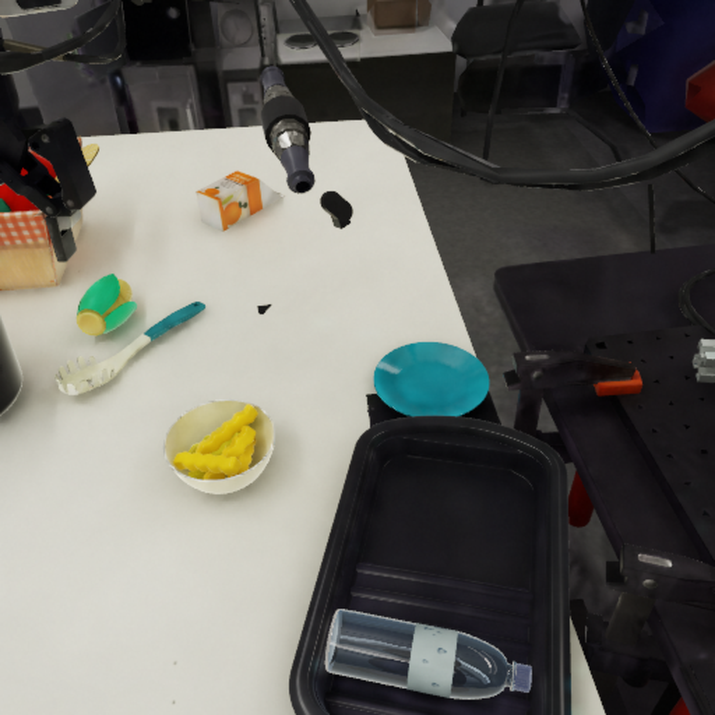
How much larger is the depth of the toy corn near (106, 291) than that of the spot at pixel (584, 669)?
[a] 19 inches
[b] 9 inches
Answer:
b
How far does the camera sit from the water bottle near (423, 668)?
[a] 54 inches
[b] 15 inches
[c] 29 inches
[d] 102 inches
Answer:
b
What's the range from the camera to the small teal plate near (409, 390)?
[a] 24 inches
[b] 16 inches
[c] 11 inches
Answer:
a
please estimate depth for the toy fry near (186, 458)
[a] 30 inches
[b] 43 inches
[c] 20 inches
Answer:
c
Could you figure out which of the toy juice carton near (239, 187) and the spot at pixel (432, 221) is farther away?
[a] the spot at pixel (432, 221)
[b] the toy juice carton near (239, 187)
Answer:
a
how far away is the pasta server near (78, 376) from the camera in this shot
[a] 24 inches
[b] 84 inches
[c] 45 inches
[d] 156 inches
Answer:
a
